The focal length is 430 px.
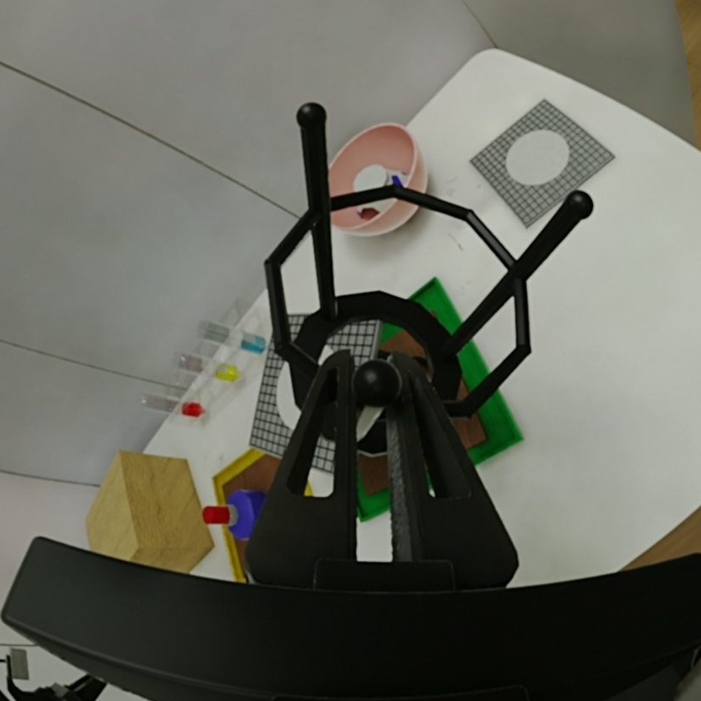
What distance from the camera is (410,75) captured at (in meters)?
0.500

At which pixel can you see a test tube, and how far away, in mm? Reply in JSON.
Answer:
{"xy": [187, 362], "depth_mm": 569}

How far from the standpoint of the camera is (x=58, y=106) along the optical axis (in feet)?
1.138

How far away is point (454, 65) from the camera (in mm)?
507

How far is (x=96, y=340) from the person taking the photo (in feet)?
2.001

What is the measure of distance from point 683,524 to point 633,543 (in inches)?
28.57

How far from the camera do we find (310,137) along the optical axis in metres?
0.135

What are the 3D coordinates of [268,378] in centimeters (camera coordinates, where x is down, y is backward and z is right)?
(2.5, -38.0, -7.3)

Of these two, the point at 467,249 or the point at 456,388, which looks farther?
the point at 467,249

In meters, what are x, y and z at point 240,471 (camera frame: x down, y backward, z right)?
(0.178, -0.599, -0.161)

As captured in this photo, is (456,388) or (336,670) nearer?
(336,670)

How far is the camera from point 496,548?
0.065m

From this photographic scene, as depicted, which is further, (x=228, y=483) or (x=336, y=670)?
(x=228, y=483)

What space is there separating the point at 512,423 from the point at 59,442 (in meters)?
0.841

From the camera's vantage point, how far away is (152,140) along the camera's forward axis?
433 mm

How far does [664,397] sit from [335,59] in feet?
1.680

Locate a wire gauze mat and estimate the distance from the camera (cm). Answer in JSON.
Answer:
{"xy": [554, 148], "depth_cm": 38.9}

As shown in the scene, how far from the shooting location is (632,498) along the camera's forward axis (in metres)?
0.281

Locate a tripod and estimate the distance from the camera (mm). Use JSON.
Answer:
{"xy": [383, 309], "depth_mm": 241}

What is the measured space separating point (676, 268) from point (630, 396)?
11.9 cm
